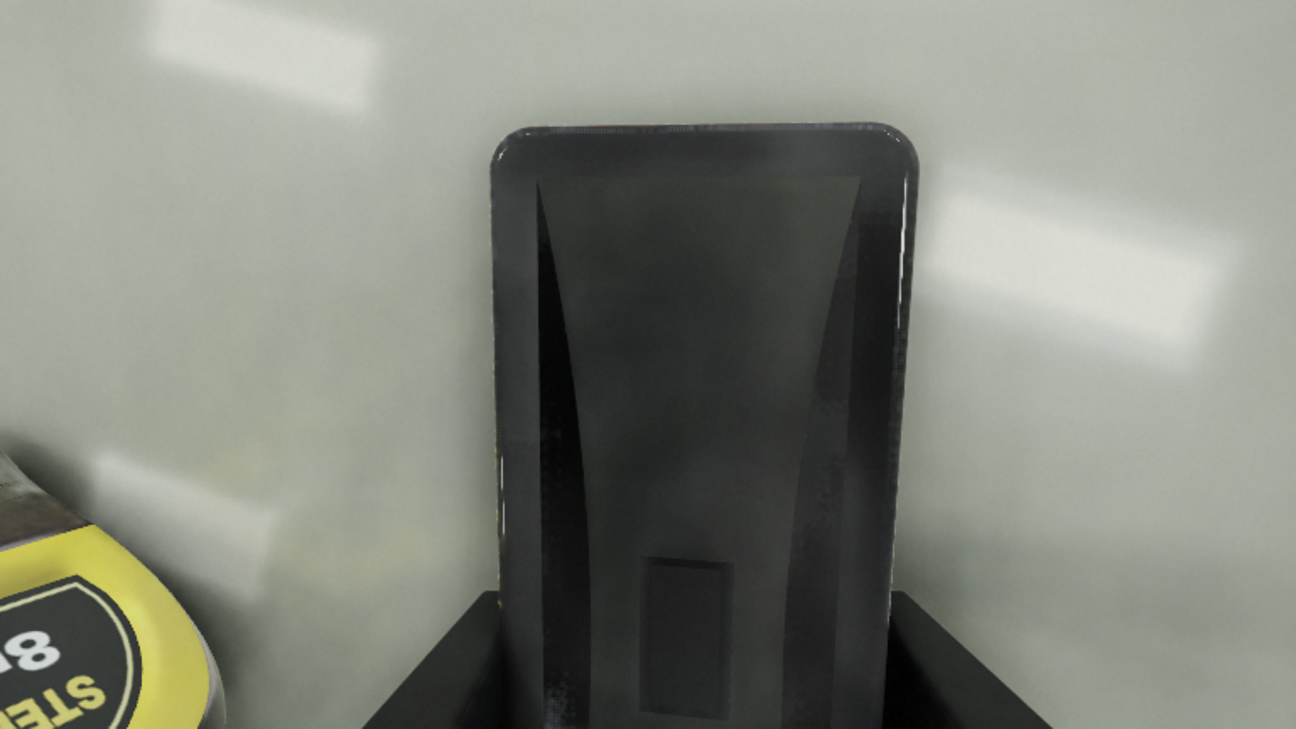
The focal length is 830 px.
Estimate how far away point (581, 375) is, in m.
0.098
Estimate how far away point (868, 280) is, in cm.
9.0
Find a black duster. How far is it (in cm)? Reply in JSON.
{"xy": [701, 404], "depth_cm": 9.6}
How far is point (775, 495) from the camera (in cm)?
9.7
